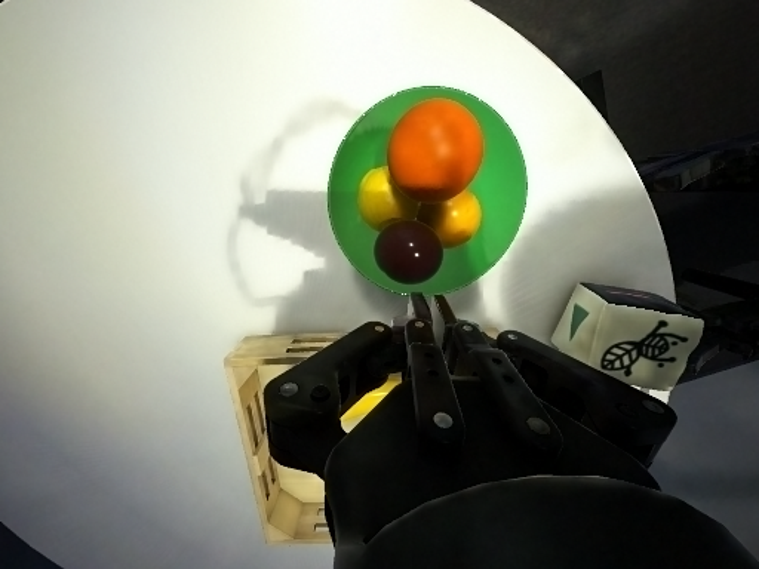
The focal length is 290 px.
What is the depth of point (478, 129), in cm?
19.6
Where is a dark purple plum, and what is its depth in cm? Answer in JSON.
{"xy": [409, 254], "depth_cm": 22.4}
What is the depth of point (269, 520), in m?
0.372
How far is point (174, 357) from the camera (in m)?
0.357
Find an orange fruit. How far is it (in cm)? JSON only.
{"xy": [446, 163], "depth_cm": 19.0}
